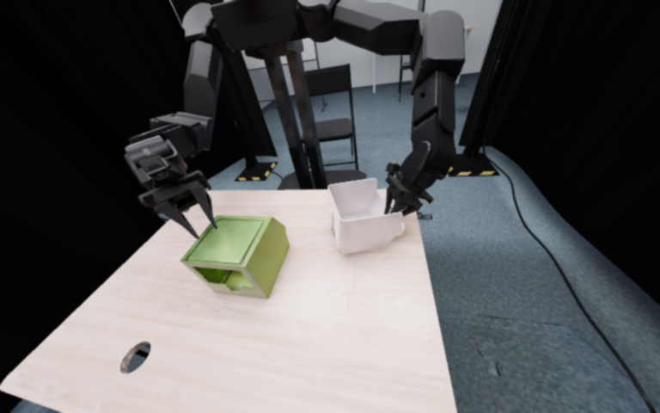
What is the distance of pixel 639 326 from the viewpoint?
0.777m

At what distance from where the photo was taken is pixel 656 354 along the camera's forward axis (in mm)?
715

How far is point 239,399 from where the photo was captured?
0.313 meters

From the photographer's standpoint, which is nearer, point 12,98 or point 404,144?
point 12,98

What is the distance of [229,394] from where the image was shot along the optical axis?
1.049ft

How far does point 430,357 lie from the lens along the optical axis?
31.8 cm

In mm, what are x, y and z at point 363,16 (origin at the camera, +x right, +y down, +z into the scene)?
(87, -496, 527)

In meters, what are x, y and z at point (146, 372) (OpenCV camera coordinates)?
(-0.328, 0.295, 0.360)

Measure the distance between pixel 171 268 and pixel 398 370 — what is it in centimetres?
57.5

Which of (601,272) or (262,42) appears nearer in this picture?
(262,42)

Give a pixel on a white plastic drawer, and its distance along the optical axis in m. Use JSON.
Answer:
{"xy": [354, 212], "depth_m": 0.561}

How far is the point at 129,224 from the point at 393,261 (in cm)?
158.8

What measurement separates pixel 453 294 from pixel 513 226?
2.051ft

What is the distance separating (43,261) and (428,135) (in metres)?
1.733

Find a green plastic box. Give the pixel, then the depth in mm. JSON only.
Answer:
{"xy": [229, 251], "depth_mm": 375}

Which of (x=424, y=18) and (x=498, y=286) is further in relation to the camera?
(x=498, y=286)

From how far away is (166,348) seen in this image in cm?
38.4

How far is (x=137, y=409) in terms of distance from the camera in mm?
322

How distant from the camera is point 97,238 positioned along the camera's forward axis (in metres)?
1.111
